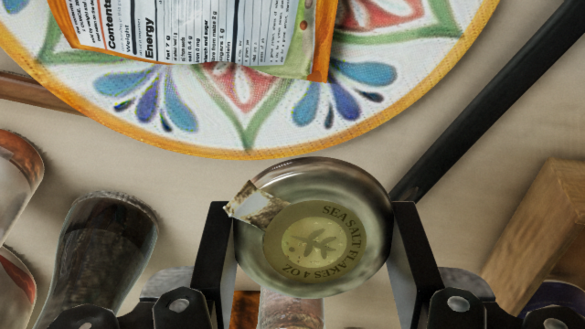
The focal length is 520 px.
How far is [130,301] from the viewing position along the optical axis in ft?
1.423

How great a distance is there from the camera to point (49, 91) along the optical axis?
29.0 cm

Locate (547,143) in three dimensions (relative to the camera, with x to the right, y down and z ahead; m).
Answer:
(0.158, -0.013, 0.319)

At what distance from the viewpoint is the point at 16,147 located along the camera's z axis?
31.5 cm

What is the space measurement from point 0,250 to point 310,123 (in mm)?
260

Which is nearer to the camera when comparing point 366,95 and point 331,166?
point 331,166

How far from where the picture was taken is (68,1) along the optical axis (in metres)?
0.235

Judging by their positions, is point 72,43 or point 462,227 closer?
point 72,43

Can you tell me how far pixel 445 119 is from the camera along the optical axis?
1.015 ft

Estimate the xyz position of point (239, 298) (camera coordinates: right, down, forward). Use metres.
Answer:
(-0.043, 0.107, 0.412)

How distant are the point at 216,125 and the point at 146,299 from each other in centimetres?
18.3

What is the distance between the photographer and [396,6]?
25.4cm

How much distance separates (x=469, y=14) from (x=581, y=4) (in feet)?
0.173

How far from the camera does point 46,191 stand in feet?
1.163

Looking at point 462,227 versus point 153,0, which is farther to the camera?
point 462,227

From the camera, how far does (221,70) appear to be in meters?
0.283

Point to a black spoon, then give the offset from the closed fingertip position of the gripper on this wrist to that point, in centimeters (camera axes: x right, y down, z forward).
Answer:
(429, 170), offset (8.0, -1.4, 16.6)

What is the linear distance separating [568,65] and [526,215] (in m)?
0.105
